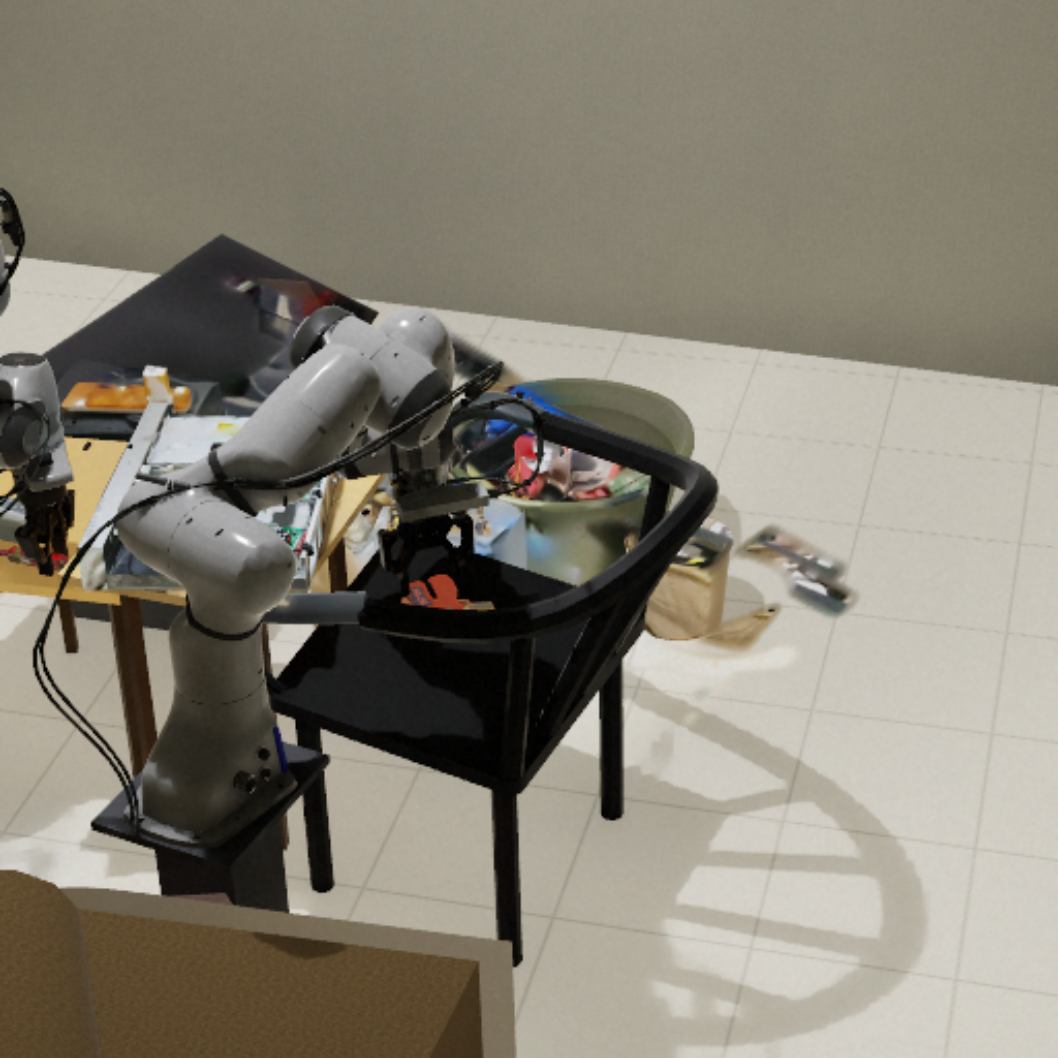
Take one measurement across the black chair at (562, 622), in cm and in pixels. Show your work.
Real size ≈ 56.1 cm
Opposite edges: (417, 764), (714, 475)
Size in pixels = √((714 − 417)² + (764 − 475)²) = 414 px
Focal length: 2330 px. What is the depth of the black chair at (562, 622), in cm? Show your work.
Depth = focal length × real size ÷ size in pixels = 2330 × 56.1 ÷ 414 = 315.7 cm
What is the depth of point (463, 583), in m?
3.506
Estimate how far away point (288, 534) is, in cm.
338.1
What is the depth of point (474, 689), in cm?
327.8
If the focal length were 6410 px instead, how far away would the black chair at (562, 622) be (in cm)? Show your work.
Depth = focal length × real size ÷ size in pixels = 6410 × 56.1 ÷ 414 = 868.6 cm
